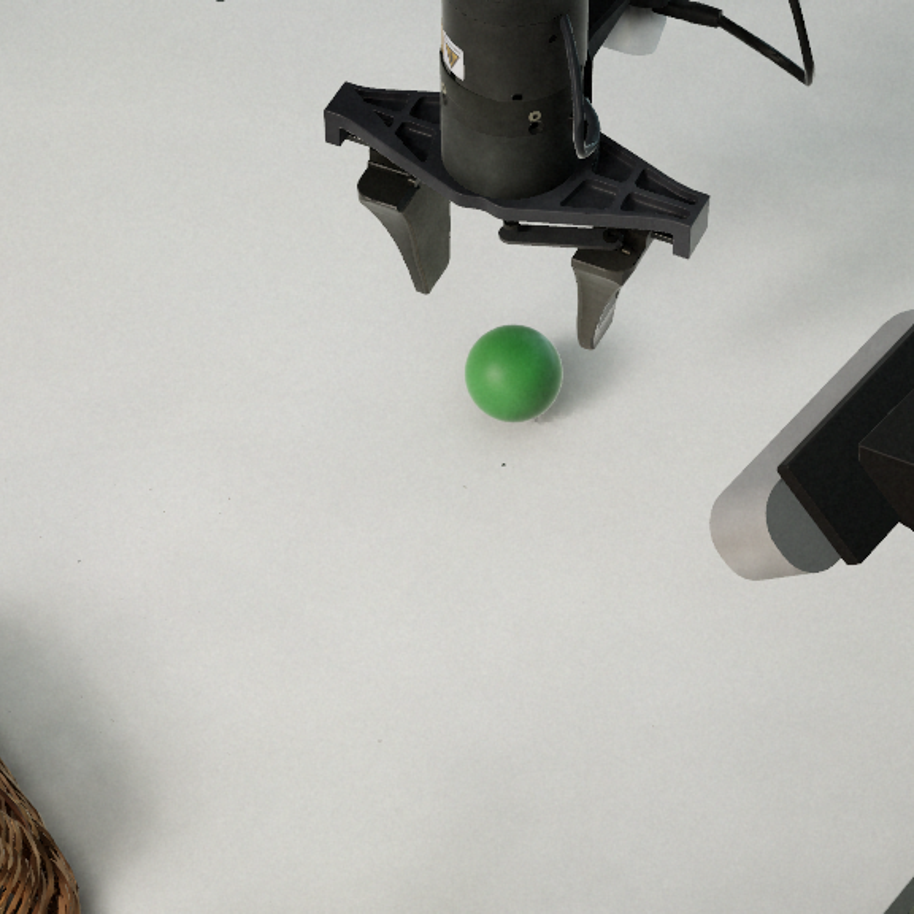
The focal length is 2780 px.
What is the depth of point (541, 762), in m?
1.130
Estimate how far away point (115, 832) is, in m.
1.129
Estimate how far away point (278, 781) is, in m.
1.138
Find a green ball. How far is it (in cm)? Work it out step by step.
Position in the image: (518, 384)
Opposite edges: (479, 339), (548, 409)
Apparent span = sqrt((548 - 479)^2 + (409 - 339)^2) = 98 px
True span ≈ 4.4 cm
Distance = focal length * true span / apparent span = 2780 * 4.4 / 98 = 124.8 cm
